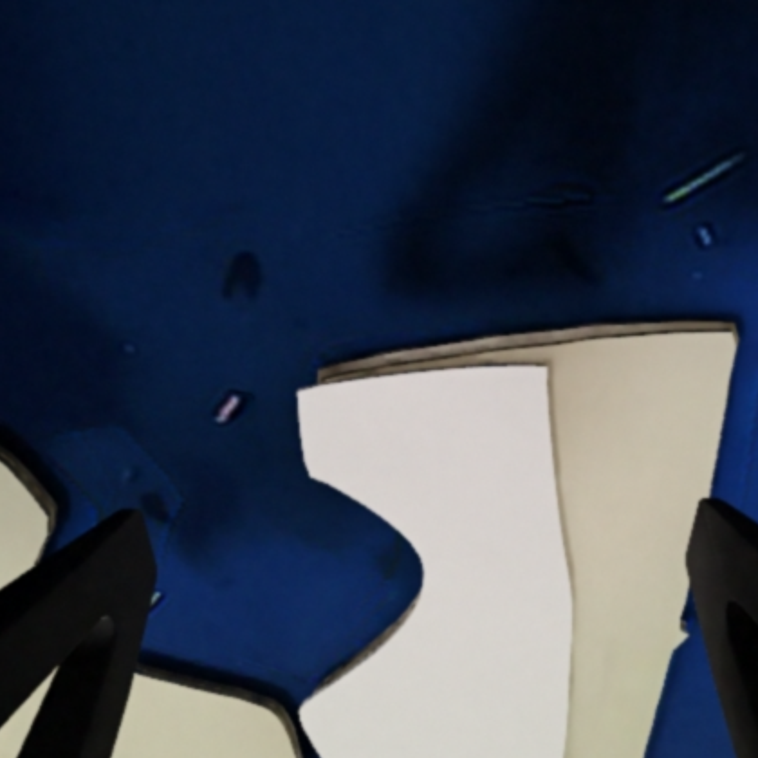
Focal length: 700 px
<question>How far is the spot at (275, 304) displaced vertically from the end effector's aim, in the end effector frame?</question>
<answer>0.5 inches up</answer>
<question>Is the spot at (601, 748) within a radius of 10 inches around the gripper fingertips?</question>
<answer>yep</answer>
<question>is the gripper right of the spot at (275, 304)</question>
<answer>yep</answer>
<question>Looking at this photo, what's the depth of the spot at (275, 304)?</question>
<answer>5.8 inches</answer>
